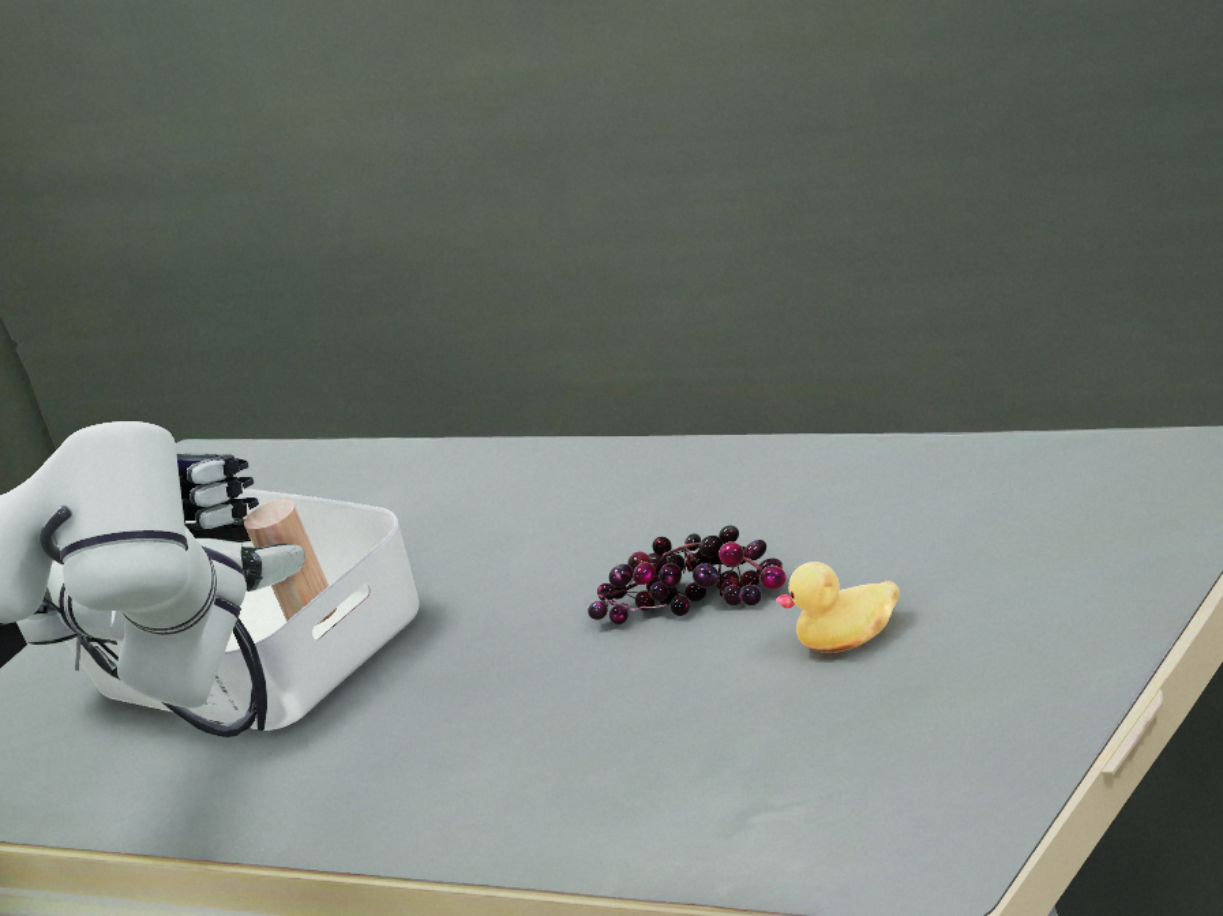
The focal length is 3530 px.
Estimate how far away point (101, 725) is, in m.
3.043
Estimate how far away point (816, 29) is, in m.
3.028
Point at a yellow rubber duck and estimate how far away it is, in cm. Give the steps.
Location: (847, 630)
Edges: (778, 596), (885, 625)
Size in pixels = sqrt((885 - 778)**2 + (625 - 596)**2) = 111 px
Physical size ~ 8.6 cm
Depth = focal length * physical size / size in pixels = 3530 * 8.6 / 111 = 273.5 cm
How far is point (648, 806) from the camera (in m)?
2.637
